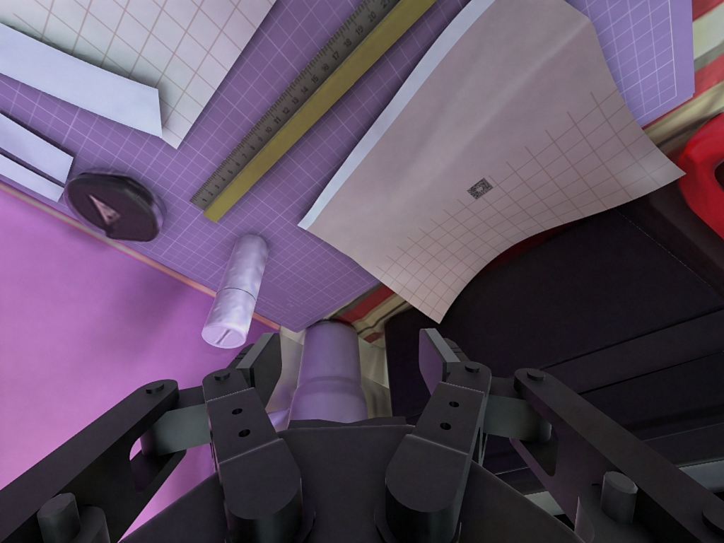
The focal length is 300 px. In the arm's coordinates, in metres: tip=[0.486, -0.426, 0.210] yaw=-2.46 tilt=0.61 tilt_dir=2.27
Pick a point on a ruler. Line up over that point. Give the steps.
Ruler: pixel (287, 128)
Spot straight below the gripper: (346, 189)
Error right in the picture ≈ -0.041 m
Error up in the picture ≈ 0.051 m
Picture right, in the arm's axes = (cos(yaw), sin(yaw)) = (cos(-2.46), sin(-2.46)) = (-0.777, -0.630)
Picture up, in the arm's axes = (-sin(yaw), cos(yaw)) = (0.630, -0.777)
Move = error right × picture right + error up × picture up = -0.041 × (-0.777, -0.630) + 0.051 × (0.630, -0.777) = (0.064, -0.014) m
Target = tip + move = (0.486, -0.426) + (0.064, -0.014) = (0.550, -0.440) m
Distance to move = √(0.064² + (-0.014)²) = 0.066 m
Already lined up (within 0.02 m)? 0.066 ≥ 0.02, so no
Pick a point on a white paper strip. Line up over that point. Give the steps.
White paper strip: pixel (61, 71)
Spot straight below the gripper: (346, 189)
Error right in the picture ≈ -0.173 m
Error up in the picture ≈ 0.086 m
Picture right, in the arm's axes = (cos(yaw), sin(yaw)) = (cos(-2.46), sin(-2.46)) = (-0.777, -0.630)
Picture up, in the arm's axes = (-sin(yaw), cos(yaw)) = (0.630, -0.777)
Move = error right × picture right + error up × picture up = -0.173 × (-0.777, -0.630) + 0.086 × (0.630, -0.777) = (0.189, 0.042) m
Target = tip + move = (0.486, -0.426) + (0.189, 0.042) = (0.675, -0.384) m
Distance to move = √(0.189² + 0.042²) = 0.194 m
Already lined up (within 0.02 m)? 0.194 ≥ 0.02, so no
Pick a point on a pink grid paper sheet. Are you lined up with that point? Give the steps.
Pink grid paper sheet: pixel (532, 144)
Spot straight below the gripper: (346, 189)
Error right in the picture ≈ 0.142 m
Error up in the picture ≈ 0.039 m
Picture right, in the arm's axes = (cos(yaw), sin(yaw)) = (cos(-2.46), sin(-2.46)) = (-0.777, -0.630)
Picture up, in the arm's axes = (-sin(yaw), cos(yaw)) = (0.630, -0.777)
Move = error right × picture right + error up × picture up = 0.142 × (-0.777, -0.630) + 0.039 × (0.630, -0.777) = (-0.086, -0.120) m
Target = tip + move = (0.486, -0.426) + (-0.086, -0.120) = (0.400, -0.546) m
Distance to move = √((-0.086)² + (-0.120)²) = 0.148 m
Lined up (within 0.02 m)? 0.148 ≥ 0.02, so no
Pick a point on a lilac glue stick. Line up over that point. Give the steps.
Lilac glue stick: pixel (242, 261)
Spot straight below the gripper: (346, 189)
Error right in the picture ≈ -0.095 m
Error up in the picture ≈ -0.050 m
Picture right, in the arm's axes = (cos(yaw), sin(yaw)) = (cos(-2.46), sin(-2.46)) = (-0.777, -0.630)
Picture up, in the arm's axes = (-sin(yaw), cos(yaw)) = (0.630, -0.777)
Move = error right × picture right + error up × picture up = -0.095 × (-0.777, -0.630) + (-0.050) × (0.630, -0.777) = (0.042, 0.099) m
Target = tip + move = (0.486, -0.426) + (0.042, 0.099) = (0.528, -0.327) m
Distance to move = √(0.042² + 0.099²) = 0.108 m
Already lined up (within 0.02 m)? 0.108 ≥ 0.02, so no
